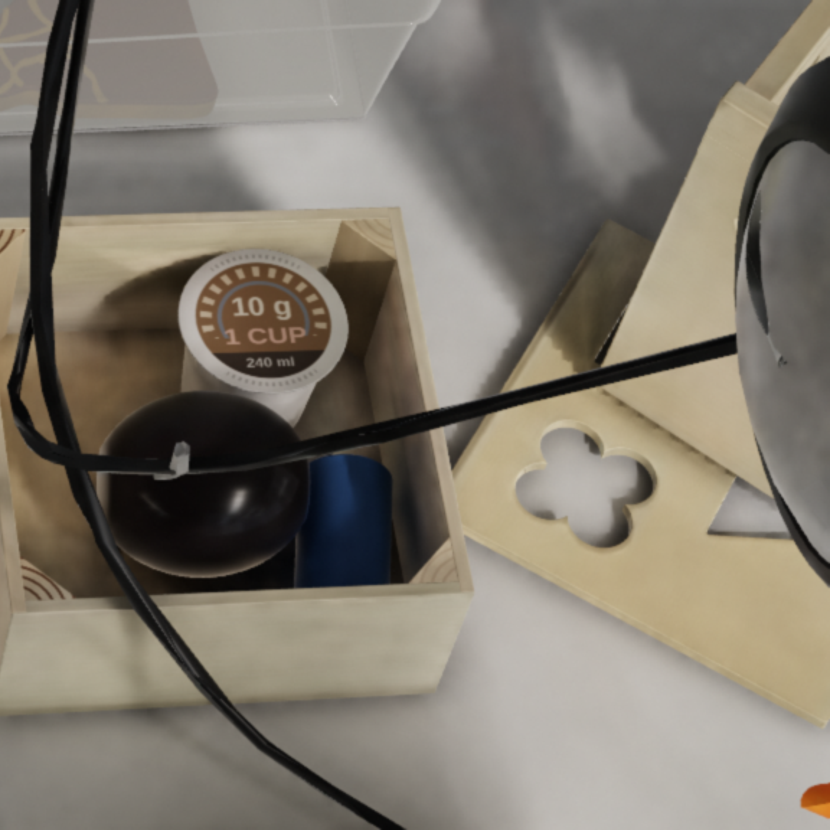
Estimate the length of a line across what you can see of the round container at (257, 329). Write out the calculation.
Actual size ~ 5.0 cm
Edges: (178, 304), (341, 357)
Size in the image = sqrt((341 - 178)**2 + (357 - 304)**2) = 171 px
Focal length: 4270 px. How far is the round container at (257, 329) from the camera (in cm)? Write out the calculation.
Depth = focal length * actual size / size in the image = 4270 * 5.0 / 171 = 124.9 cm
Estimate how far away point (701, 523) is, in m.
1.293
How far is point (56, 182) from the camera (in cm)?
111.7
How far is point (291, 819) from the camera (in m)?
1.227
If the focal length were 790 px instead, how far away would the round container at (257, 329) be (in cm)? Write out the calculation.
Depth = focal length * actual size / size in the image = 790 * 5.0 / 171 = 23.1 cm
